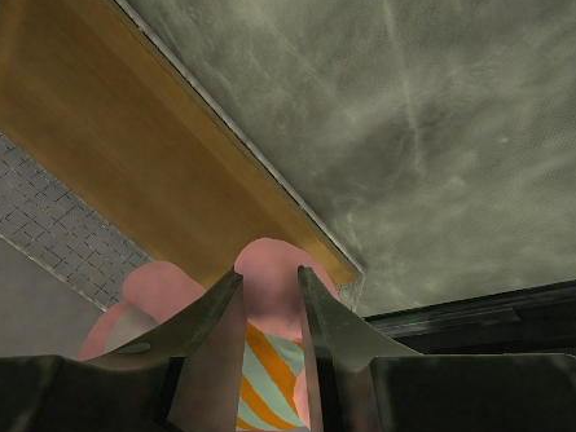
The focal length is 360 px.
What's the depth of the surface at [111, 127] in this frame?
Options: 27 centimetres | 48 centimetres
Answer: 27 centimetres
What's the depth of the surface at [373, 207] in this frame?
Options: 25 centimetres | 218 centimetres | 52 centimetres | 106 centimetres
Answer: 25 centimetres
What's the depth of the surface at [273, 256] in this frame?
Options: 23 centimetres | 14 centimetres | 8 centimetres | 5 centimetres
Answer: 14 centimetres
